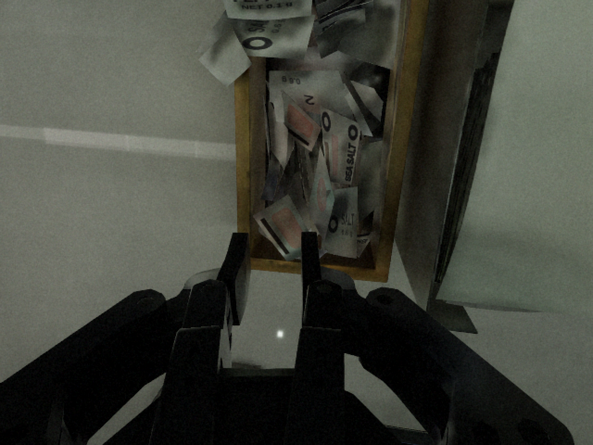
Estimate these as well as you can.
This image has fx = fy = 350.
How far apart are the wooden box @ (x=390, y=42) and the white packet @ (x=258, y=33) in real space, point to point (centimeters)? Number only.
6.5
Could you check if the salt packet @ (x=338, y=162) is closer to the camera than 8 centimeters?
no
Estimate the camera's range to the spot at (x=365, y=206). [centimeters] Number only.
20.0
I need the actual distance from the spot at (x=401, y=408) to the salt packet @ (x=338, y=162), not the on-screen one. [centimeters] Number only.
23.9
